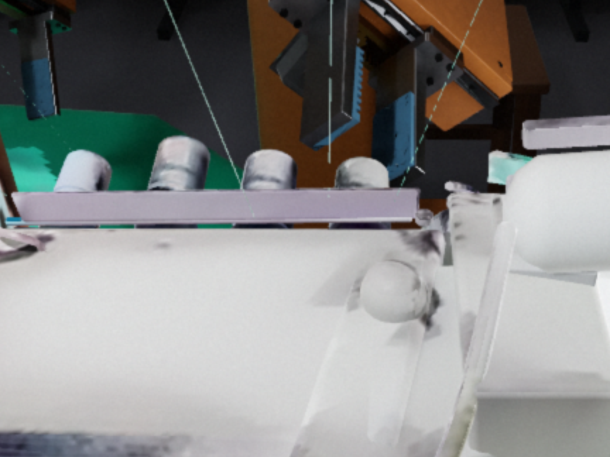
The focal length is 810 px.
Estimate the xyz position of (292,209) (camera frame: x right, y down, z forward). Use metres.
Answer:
(-0.004, -0.006, 0.271)

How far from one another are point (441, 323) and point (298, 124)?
2.432 feet

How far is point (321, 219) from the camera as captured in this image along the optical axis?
27.4 cm

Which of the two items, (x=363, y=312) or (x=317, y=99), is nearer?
(x=363, y=312)

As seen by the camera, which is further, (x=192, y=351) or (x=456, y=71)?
(x=456, y=71)

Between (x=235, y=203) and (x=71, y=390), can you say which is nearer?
(x=71, y=390)

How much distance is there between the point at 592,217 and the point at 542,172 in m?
0.02

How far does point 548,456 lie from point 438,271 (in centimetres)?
6.7

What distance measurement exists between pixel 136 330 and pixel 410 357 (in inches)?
3.10

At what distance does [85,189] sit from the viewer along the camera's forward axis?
30.7cm

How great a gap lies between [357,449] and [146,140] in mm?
892

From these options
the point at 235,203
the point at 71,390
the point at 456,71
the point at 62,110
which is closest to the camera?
the point at 71,390

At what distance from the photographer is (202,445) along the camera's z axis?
205 millimetres

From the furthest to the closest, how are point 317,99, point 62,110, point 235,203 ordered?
point 62,110
point 317,99
point 235,203

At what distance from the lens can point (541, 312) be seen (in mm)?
211

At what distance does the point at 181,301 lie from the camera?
24.3 cm

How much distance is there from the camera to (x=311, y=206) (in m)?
0.27

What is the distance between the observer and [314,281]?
0.805 ft

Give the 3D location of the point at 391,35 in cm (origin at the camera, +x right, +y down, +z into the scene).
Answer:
(4.0, -8.9, 37.5)

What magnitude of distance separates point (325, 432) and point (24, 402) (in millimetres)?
81

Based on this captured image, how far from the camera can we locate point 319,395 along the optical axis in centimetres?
21.0

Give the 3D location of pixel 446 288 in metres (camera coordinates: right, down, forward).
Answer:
(0.043, 0.018, 0.244)

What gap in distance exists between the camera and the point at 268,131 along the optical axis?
0.97m
